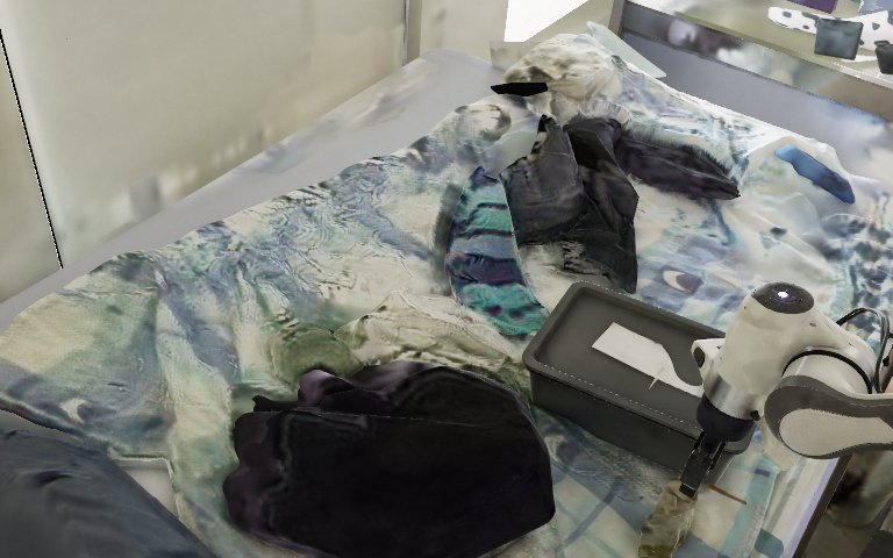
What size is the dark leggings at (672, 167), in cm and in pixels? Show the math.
Physical size ≈ 27.6 cm
Endpoints: (614, 153), (734, 183)
Size in the image = √((734 - 614)² + (183 - 153)²) = 124 px
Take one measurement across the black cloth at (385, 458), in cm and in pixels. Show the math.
Physical size ≈ 47.1 cm
Endpoints: (238, 458), (549, 458)
Size in the image = 549 - 238 = 311 px
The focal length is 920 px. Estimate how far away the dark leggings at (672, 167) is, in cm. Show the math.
Depth = focal length × physical size / size in the image = 920 × 27.6 / 124 = 204.8 cm
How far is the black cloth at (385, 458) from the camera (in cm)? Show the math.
Depth = focal length × physical size / size in the image = 920 × 47.1 / 311 = 139.3 cm
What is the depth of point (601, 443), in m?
1.530
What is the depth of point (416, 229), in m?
1.843
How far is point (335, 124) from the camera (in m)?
2.243
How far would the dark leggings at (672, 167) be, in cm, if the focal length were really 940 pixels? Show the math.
Depth = focal length × physical size / size in the image = 940 × 27.6 / 124 = 209.2 cm
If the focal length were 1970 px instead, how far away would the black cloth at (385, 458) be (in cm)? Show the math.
Depth = focal length × physical size / size in the image = 1970 × 47.1 / 311 = 298.4 cm
